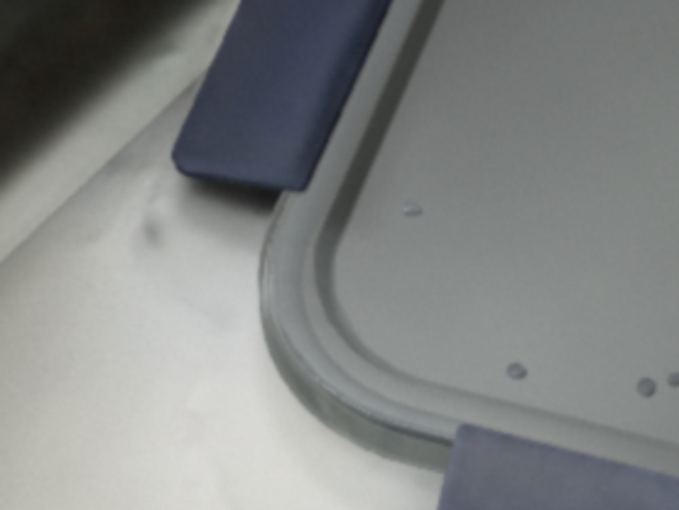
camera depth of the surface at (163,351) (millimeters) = 773
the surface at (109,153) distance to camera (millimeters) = 798
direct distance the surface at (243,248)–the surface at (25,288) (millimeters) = 40
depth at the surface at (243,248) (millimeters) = 786
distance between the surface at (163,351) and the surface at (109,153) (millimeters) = 44
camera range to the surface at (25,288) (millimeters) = 781
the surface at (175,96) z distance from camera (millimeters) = 805
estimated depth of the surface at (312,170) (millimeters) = 778
